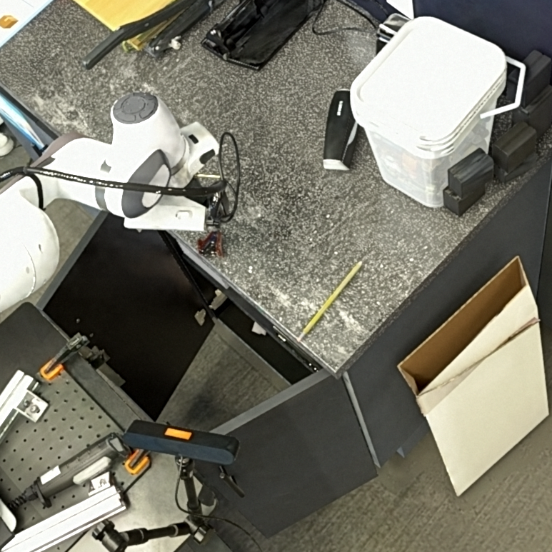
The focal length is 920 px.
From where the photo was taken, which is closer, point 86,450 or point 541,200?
point 86,450

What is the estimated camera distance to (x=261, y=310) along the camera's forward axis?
65.08 inches

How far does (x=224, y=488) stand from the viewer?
1802mm

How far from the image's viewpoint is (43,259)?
114.5cm

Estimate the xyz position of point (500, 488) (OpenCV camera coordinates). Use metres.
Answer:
(0.549, 0.518, 2.268)

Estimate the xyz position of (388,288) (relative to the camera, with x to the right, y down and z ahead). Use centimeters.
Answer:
(19.7, 2.2, 161.0)

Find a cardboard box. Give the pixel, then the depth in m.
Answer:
(482, 402), 1.970 m

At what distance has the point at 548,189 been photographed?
186.9cm

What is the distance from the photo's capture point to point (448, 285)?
1776mm

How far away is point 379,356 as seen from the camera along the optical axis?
5.693 feet

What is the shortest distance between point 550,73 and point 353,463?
956mm

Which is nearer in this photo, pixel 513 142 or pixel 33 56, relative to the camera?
pixel 513 142

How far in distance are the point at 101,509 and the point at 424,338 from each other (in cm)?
71.7

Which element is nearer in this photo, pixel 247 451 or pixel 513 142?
pixel 513 142

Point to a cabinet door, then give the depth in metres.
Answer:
(317, 465), 1.956 metres

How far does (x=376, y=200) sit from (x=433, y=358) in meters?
0.369

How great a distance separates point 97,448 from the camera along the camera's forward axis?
163.8cm

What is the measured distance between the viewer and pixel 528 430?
2.299 m

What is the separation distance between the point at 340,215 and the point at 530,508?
99.2 centimetres
